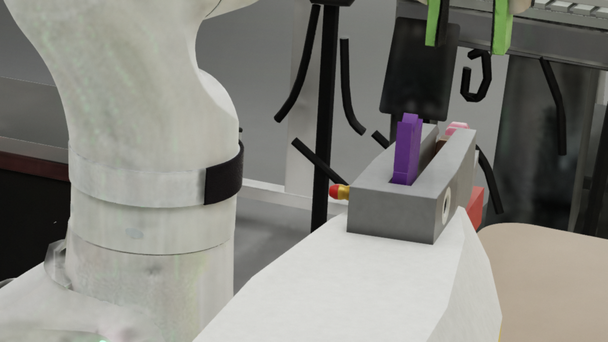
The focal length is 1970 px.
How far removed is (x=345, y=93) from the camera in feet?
10.07

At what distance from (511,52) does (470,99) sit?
0.09 m

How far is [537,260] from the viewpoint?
135.3 cm

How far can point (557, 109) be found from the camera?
8.654 feet

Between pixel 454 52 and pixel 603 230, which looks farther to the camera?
pixel 603 230

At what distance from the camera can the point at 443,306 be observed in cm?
88.7

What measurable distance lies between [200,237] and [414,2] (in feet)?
4.75

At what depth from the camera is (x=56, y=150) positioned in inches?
93.71

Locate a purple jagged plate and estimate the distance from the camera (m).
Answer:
(410, 127), 0.970 m

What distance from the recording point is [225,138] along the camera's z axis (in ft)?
4.15

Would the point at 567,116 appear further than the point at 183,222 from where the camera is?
Yes

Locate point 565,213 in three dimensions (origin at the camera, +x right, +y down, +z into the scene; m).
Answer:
(0.371, 0.060, 2.792)

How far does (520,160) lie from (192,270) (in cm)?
156.8

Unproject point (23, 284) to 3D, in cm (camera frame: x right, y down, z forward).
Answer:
(-19.0, 7.7, 133.1)

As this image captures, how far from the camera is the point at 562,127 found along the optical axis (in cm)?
264.2

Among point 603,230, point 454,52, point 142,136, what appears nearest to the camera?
point 142,136

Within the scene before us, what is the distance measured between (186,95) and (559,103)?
4.831 ft

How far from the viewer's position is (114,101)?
1.21 meters
